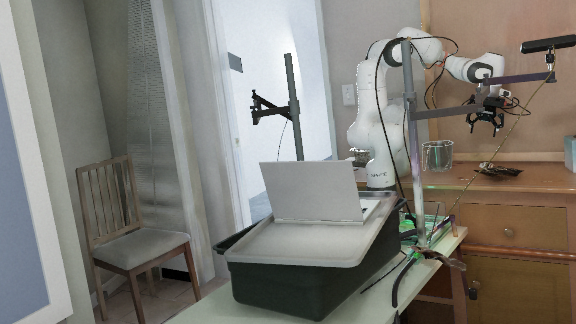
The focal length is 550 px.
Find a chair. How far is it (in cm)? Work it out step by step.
Pixel: (135, 254)
Opposite edges: (88, 255), (187, 234)
Apparent size = √((187 - 88)² + (255 - 234)²) = 101 px
Physical size ≈ 60.1 cm
Distance from the camera = focal length · physical size / apparent size = 550 · 60.1 / 101 = 327.3 cm
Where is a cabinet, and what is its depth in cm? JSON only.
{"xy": [511, 229], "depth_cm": 217.2}
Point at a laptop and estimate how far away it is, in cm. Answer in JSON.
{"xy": [303, 191], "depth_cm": 170.9}
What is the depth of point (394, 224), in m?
1.845
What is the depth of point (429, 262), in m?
1.846
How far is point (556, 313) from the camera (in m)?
2.161
